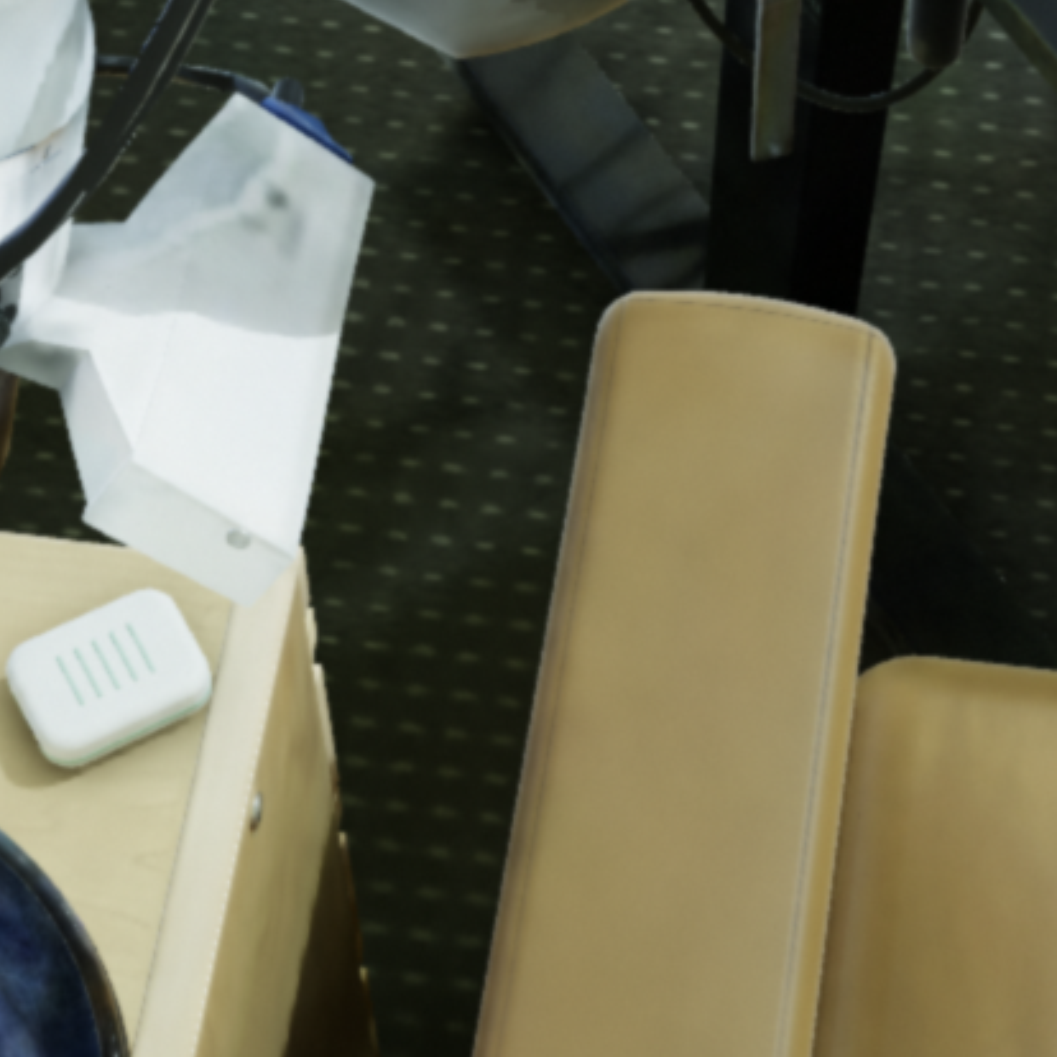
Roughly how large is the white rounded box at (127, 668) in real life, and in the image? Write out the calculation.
Real size ≈ 5.7 cm
Opposite edges: (24, 717), (193, 637)
Size in pixels = √((193 − 24)² + (717 − 637)²) = 187 px
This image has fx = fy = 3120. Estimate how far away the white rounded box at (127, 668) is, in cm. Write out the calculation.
Distance = focal length × real size ÷ size in pixels = 3120 × 5.7 ÷ 187 = 95.1 cm
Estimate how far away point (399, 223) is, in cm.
194.6
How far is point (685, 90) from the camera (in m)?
2.00
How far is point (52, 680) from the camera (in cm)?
96.5
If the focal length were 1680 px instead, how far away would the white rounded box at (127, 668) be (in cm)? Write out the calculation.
Distance = focal length × real size ÷ size in pixels = 1680 × 5.7 ÷ 187 = 51.2 cm
